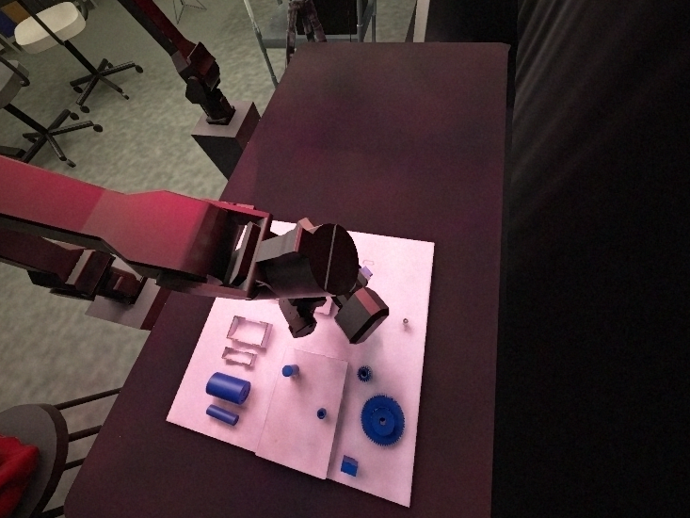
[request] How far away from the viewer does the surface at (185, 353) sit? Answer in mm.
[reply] 434 millimeters
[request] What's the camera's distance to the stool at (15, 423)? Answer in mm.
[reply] 714 millimeters
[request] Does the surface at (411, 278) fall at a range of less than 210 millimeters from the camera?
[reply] no
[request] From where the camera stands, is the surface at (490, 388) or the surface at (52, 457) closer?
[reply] the surface at (490, 388)
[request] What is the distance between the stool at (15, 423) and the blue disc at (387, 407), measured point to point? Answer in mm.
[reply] 1143 millimeters
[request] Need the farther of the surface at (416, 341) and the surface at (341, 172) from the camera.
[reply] the surface at (341, 172)
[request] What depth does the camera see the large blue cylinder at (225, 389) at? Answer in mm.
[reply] 368 millimeters
